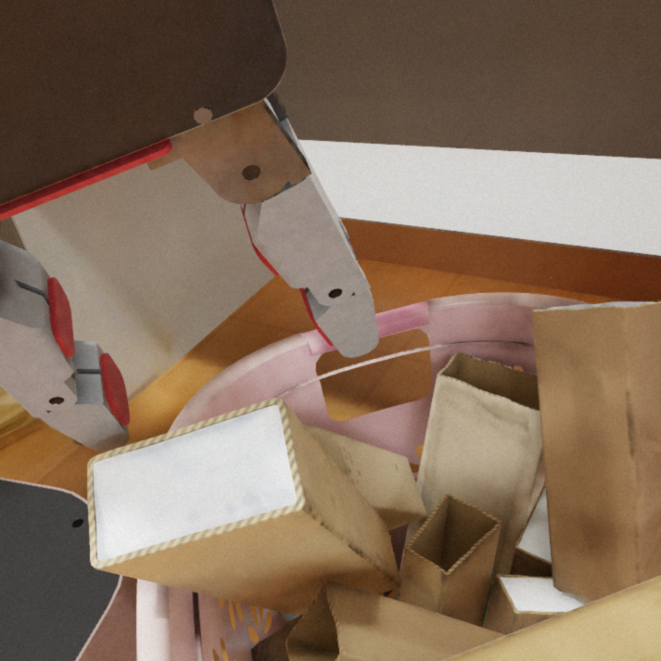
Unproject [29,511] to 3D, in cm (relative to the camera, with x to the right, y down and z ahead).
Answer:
(-31.5, 18.9, 67.6)

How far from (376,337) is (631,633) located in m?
0.198

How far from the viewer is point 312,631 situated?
1.327ft

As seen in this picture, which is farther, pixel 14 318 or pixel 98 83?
pixel 14 318

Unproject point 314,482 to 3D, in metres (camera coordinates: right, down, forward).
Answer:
(-0.007, 0.067, 0.288)

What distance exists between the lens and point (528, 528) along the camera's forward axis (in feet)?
1.712

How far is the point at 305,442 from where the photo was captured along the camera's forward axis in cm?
29.4

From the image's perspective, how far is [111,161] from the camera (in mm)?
181

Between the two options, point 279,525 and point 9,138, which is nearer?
point 9,138

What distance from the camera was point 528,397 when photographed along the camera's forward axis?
53.4cm

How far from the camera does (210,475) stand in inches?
10.57

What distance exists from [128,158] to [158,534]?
156 mm

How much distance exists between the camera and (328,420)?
561 mm

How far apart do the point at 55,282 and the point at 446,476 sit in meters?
0.387

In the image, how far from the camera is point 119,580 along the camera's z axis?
23.19 inches

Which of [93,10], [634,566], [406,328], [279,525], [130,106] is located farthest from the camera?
[406,328]

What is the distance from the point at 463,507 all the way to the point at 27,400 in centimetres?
32.8
